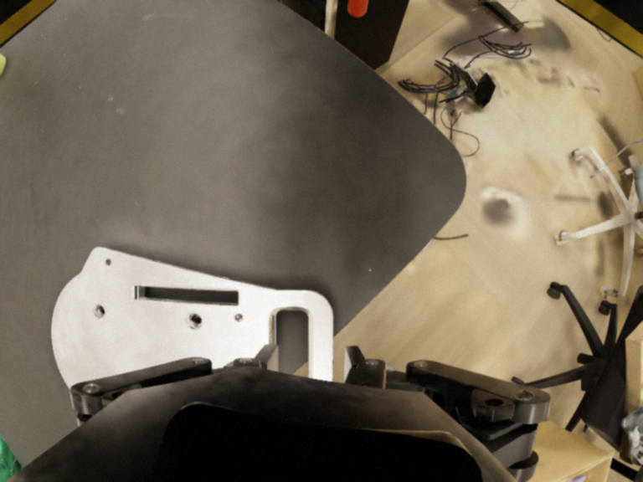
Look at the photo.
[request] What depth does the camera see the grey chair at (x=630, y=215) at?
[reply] 86.2 centimetres.
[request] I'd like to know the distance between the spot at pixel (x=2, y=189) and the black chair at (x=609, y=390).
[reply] 135.6 centimetres.
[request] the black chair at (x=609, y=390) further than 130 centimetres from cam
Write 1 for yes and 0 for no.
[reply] 0
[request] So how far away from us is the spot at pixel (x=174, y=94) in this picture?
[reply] 28.4 centimetres.
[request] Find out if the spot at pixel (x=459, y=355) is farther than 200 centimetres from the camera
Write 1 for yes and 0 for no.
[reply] 0
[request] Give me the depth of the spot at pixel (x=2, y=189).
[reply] 27.0 centimetres.
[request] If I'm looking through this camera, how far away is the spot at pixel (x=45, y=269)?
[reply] 26.1 centimetres.
